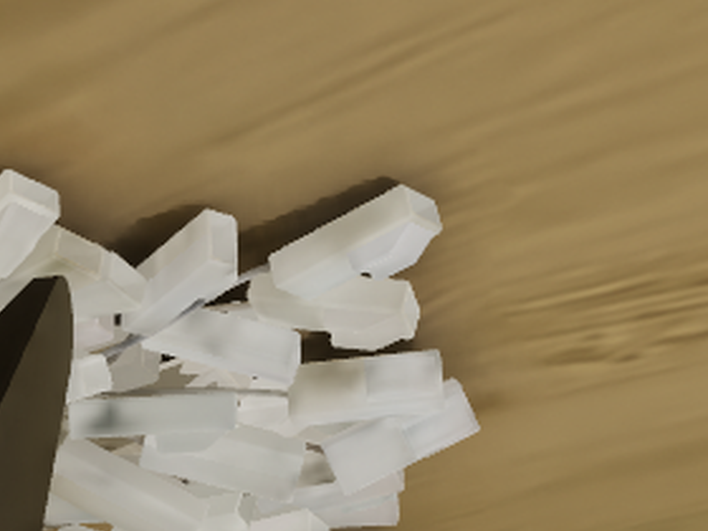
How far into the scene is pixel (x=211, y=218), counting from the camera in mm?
Looks like 280 mm.

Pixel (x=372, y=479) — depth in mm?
Maybe 313 mm.

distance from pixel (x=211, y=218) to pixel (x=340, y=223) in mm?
I get 20 mm.

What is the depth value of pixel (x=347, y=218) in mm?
About 275 mm.

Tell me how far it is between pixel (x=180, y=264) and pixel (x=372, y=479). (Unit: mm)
57 mm or so.

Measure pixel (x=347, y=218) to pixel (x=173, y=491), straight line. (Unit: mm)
Approximately 58 mm.

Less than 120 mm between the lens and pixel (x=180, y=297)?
no

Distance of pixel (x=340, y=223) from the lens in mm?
Looks like 276 mm.

